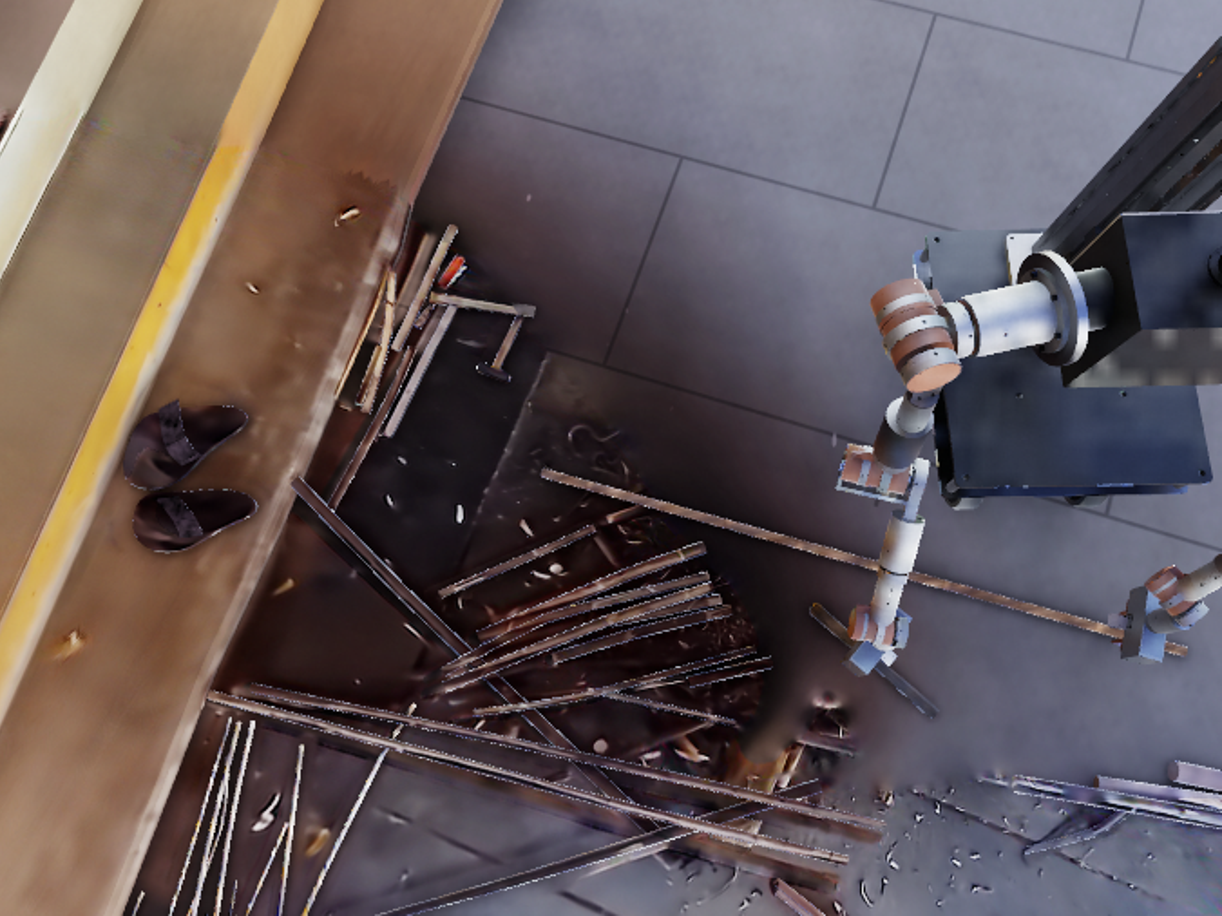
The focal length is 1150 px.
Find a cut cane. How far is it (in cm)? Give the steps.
Pixel: (612, 582)
Endpoints: (478, 636), (704, 545)
Size in pixels = sqrt((704 - 478)**2 + (636 - 545)**2) = 244 px
Physical size ~ 52.5 cm
Depth = focal length * physical size / size in pixels = 1150 * 52.5 / 244 = 247.4 cm
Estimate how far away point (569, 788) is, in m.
2.342
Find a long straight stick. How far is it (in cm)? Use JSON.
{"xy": [370, 560], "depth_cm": 250.9}
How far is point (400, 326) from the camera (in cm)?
268.4
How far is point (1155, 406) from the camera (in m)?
2.171
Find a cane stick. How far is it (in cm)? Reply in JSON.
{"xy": [849, 560], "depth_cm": 247.8}
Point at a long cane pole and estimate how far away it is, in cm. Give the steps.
Pixel: (569, 791)
Endpoints: (208, 696), (847, 862)
Size in pixels = sqrt((847 - 208)**2 + (862 - 696)**2) = 660 px
Physical size ~ 134.9 cm
Depth = focal length * physical size / size in pixels = 1150 * 134.9 / 660 = 235.1 cm
